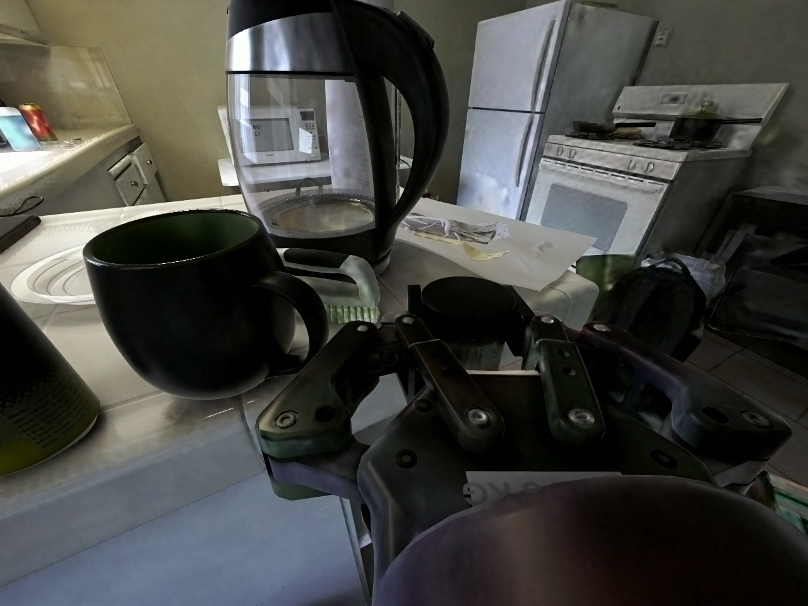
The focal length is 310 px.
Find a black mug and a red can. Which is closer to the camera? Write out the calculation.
Black mug: at (173, 320), depth ≈ 15.3 cm
Red can: at (36, 125), depth ≈ 119.2 cm
Depths: 15.3 < 119.2
Closer to the camera: black mug
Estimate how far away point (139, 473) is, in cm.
17.9
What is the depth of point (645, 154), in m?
1.464
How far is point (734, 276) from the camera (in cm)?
138.2
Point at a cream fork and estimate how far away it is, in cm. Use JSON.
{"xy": [472, 252], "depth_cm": 39.5}
